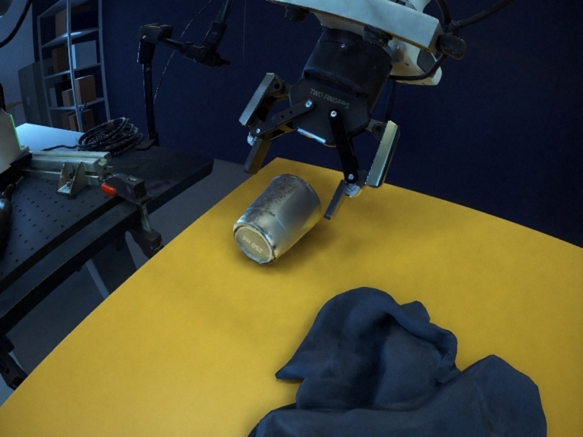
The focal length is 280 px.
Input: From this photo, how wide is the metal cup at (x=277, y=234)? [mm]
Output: Best guess: 55 millimetres.
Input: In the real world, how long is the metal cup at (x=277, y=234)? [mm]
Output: About 91 millimetres.
